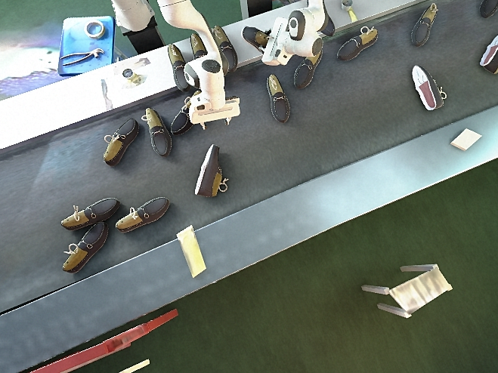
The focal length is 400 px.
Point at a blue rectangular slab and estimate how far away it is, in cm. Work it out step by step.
Pixel: (72, 38)
Endpoints: (60, 46), (114, 46)
Apparent span = 114 - 60 = 54 px
True span ≈ 26.5 cm
Depth = focal length · true span / apparent span = 400 · 26.5 / 54 = 196.3 cm
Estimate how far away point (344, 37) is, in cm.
201.8
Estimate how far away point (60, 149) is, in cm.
180.1
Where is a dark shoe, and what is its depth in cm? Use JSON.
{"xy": [214, 176], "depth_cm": 173.1}
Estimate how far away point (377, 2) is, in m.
2.041
